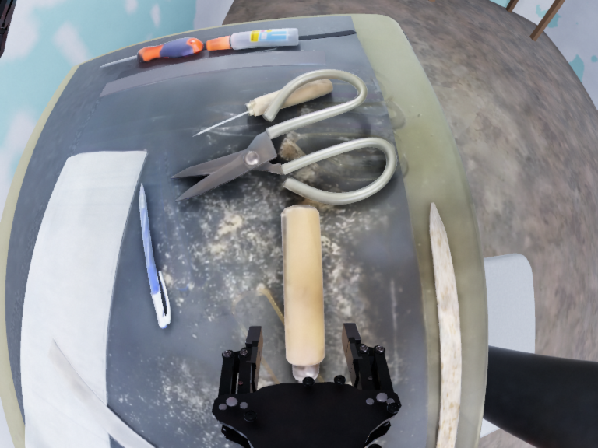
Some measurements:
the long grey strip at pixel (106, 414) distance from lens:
6.5 inches
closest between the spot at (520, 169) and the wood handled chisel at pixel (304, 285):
the wood handled chisel at pixel (304, 285)
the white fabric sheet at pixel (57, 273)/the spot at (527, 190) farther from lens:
the spot at (527, 190)
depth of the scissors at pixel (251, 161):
8.6 inches
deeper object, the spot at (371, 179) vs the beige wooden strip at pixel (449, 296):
the spot at (371, 179)
